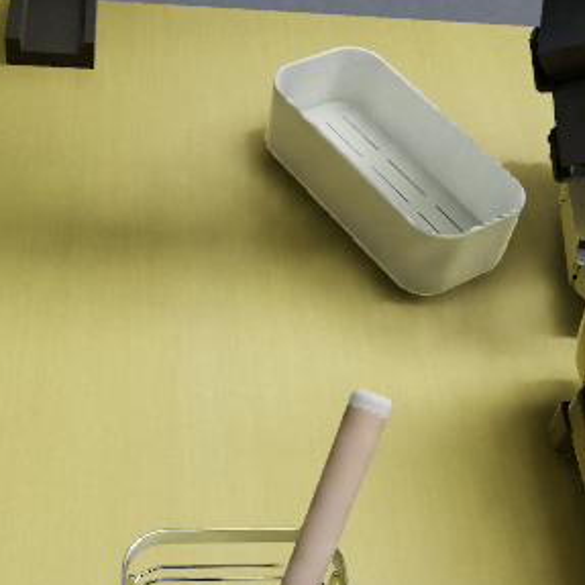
The point at (361, 117) sits 70.0 cm from the camera.
Along the camera's viewing axis, the point at (441, 308) is 61.4 cm out.
The estimated distance from the point at (327, 514) to the white rectangular dish at pixel (427, 200) is 31.5 cm.
As the crow flies, the point at (247, 418) to the point at (288, 294) is 8.7 cm.
